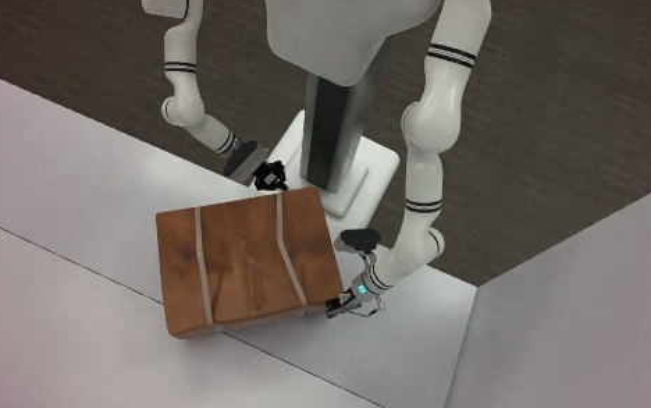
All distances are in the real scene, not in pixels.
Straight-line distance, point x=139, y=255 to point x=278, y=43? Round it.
0.65 meters
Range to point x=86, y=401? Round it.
0.97 meters
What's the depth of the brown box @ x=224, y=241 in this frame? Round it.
1.00 meters
